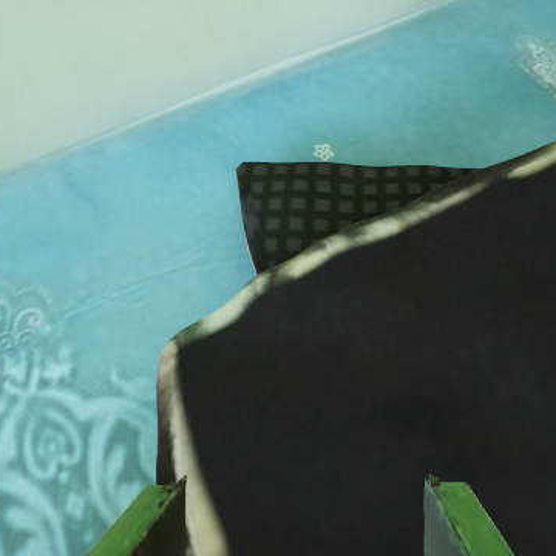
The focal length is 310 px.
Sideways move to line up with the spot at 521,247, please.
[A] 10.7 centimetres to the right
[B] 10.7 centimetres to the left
A
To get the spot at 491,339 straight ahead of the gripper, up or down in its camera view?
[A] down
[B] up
B
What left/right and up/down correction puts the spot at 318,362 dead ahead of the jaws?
0.1 centimetres to the right, then 1.4 centimetres up.
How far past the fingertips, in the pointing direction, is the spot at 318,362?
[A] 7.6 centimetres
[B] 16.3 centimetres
A
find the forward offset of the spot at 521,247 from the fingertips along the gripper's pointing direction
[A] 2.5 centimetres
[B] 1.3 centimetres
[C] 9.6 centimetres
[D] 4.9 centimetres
C
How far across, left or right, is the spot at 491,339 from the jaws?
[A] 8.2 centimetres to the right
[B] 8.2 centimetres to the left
A
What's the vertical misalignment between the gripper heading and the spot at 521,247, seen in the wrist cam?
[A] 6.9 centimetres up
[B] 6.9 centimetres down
A
